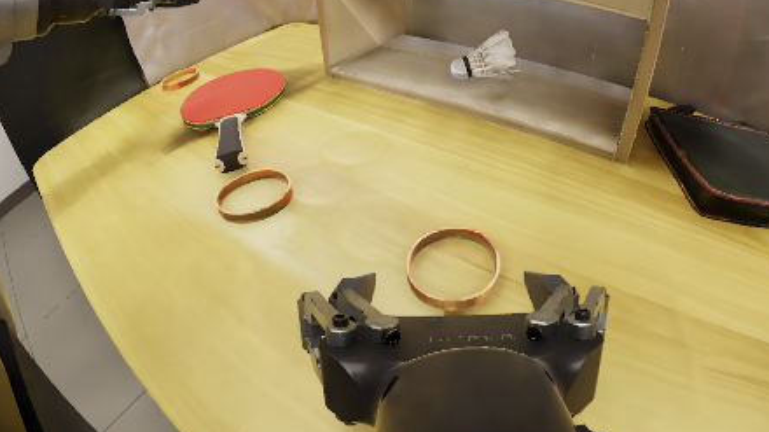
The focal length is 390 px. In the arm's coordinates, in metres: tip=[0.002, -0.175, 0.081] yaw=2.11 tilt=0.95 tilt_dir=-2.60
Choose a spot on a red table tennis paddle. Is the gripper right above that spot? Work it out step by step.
Red table tennis paddle: at (210, 107)
Spot straight below the gripper: (447, 302)
Error right in the picture ≈ -0.289 m
Error up in the picture ≈ 0.255 m
Picture right, in the arm's axes = (cos(yaw), sin(yaw)) = (cos(2.11), sin(2.11)) = (-0.513, 0.858)
Picture up, in the arm's axes = (-sin(yaw), cos(yaw)) = (-0.858, -0.513)
Move = error right * picture right + error up * picture up = -0.289 * (-0.513, 0.858) + 0.255 * (-0.858, -0.513) = (-0.071, -0.379) m
Goal = tip + move = (0.002, -0.175) + (-0.071, -0.379) = (-0.069, -0.554) m
Distance to move = sqrt((-0.071)^2 + (-0.379)^2) = 0.386 m
Lined up (within 0.02 m)? 0.386 >= 0.02, so no
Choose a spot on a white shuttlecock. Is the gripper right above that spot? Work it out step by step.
White shuttlecock: at (502, 48)
Spot straight below the gripper: (447, 302)
Error right in the picture ≈ 0.075 m
Error up in the picture ≈ 0.298 m
Picture right, in the arm's axes = (cos(yaw), sin(yaw)) = (cos(2.11), sin(2.11)) = (-0.513, 0.858)
Picture up, in the arm's axes = (-sin(yaw), cos(yaw)) = (-0.858, -0.513)
Move = error right * picture right + error up * picture up = 0.075 * (-0.513, 0.858) + 0.298 * (-0.858, -0.513) = (-0.294, -0.089) m
Goal = tip + move = (0.002, -0.175) + (-0.294, -0.089) = (-0.292, -0.264) m
Distance to move = sqrt((-0.294)^2 + (-0.089)^2) = 0.307 m
Lined up (within 0.02 m)? 0.307 >= 0.02, so no
